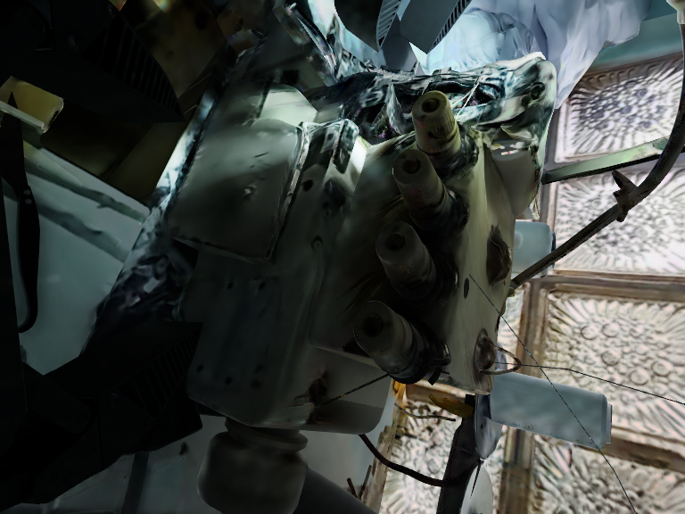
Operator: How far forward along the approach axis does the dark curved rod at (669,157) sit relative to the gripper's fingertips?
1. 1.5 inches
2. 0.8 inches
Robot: 2
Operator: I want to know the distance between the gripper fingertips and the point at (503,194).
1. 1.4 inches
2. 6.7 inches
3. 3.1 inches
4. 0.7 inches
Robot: 2
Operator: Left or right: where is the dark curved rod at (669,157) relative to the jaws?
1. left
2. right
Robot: 2
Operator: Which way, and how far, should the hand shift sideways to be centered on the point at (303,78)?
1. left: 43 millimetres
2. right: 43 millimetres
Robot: 2
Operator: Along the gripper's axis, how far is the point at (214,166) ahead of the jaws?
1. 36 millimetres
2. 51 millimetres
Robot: 2
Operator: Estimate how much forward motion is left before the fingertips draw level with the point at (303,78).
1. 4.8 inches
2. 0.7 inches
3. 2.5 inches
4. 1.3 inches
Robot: 3
